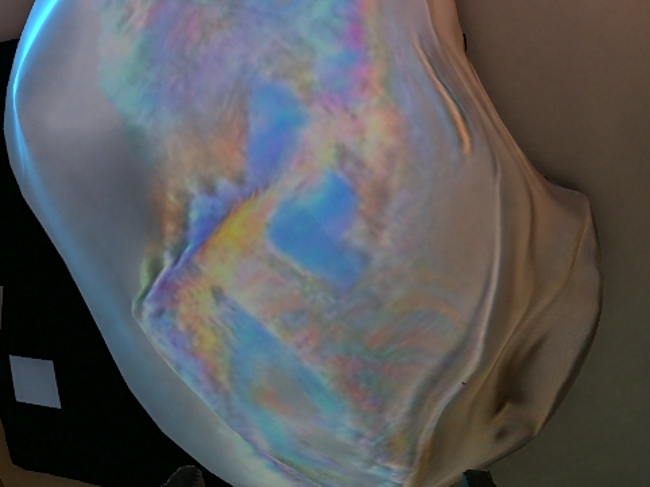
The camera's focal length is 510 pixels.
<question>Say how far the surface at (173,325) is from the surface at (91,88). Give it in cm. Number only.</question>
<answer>8.1</answer>
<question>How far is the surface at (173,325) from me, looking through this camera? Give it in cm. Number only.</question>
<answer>16.0</answer>
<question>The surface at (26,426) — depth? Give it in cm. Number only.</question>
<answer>31.3</answer>
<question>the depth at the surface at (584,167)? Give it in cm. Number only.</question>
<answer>27.2</answer>
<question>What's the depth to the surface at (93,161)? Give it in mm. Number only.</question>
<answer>155</answer>
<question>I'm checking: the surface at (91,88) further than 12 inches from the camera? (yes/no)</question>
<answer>No.</answer>
